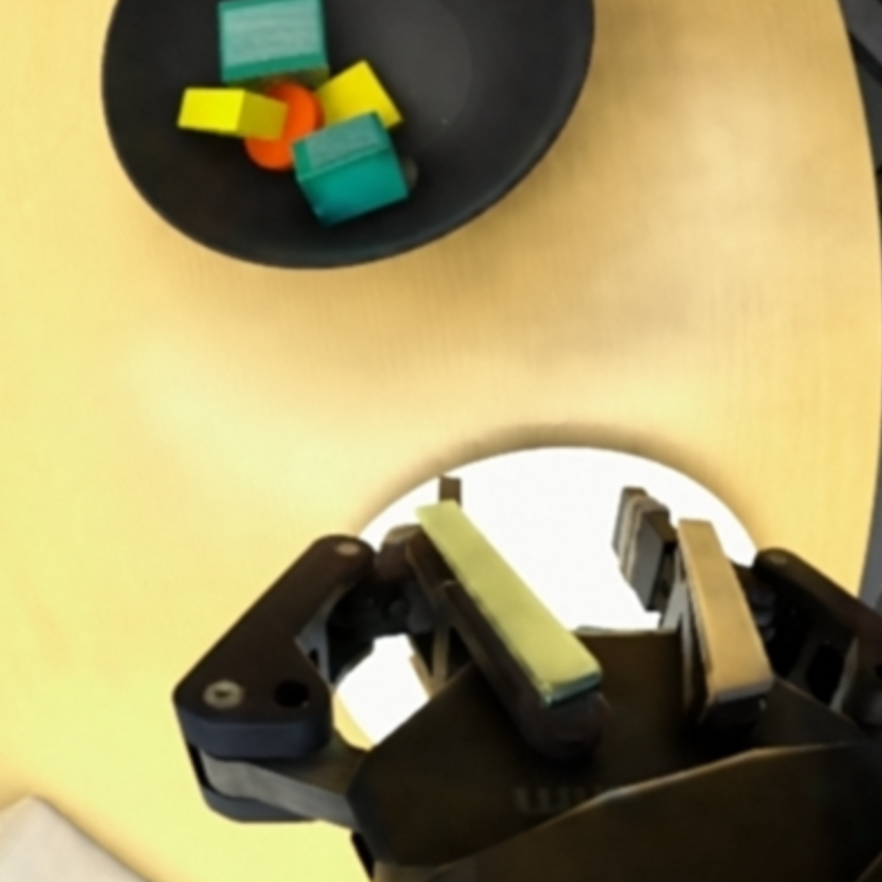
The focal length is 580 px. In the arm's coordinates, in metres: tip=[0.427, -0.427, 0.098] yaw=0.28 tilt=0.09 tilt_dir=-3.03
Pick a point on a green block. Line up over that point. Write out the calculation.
Green block: pixel (254, 54)
Spot straight below the gripper: (524, 429)
Gap right in the picture ≈ -0.112 m
Gap up in the picture ≈ 0.152 m
Picture right, in the arm's axes = (cos(yaw), sin(yaw)) = (cos(0.28), sin(0.28)) = (0.961, 0.276)
Picture up, in the arm's axes = (-sin(yaw), cos(yaw)) = (-0.276, 0.961)
Move = gap right * picture right + gap up * picture up = -0.112 * (0.961, 0.276) + 0.152 * (-0.276, 0.961) = (-0.150, 0.115) m
Target = tip + move = (0.427, -0.427) + (-0.150, 0.115) = (0.277, -0.312) m
Distance to move = sqrt((-0.150)^2 + 0.115^2) = 0.189 m
Already lined up (within 0.02 m)? 0.189 >= 0.02, so no
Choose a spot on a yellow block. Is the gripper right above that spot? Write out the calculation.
Yellow block: pixel (259, 122)
Spot straight below the gripper: (524, 429)
Gap right in the picture ≈ -0.107 m
Gap up in the picture ≈ 0.123 m
Picture right, in the arm's axes = (cos(yaw), sin(yaw)) = (cos(0.28), sin(0.28)) = (0.961, 0.276)
Picture up, in the arm's axes = (-sin(yaw), cos(yaw)) = (-0.276, 0.961)
Move = gap right * picture right + gap up * picture up = -0.107 * (0.961, 0.276) + 0.123 * (-0.276, 0.961) = (-0.137, 0.089) m
Target = tip + move = (0.427, -0.427) + (-0.137, 0.089) = (0.290, -0.338) m
Distance to move = sqrt((-0.137)^2 + 0.089^2) = 0.163 m
Lined up (within 0.02 m)? 0.163 >= 0.02, so no
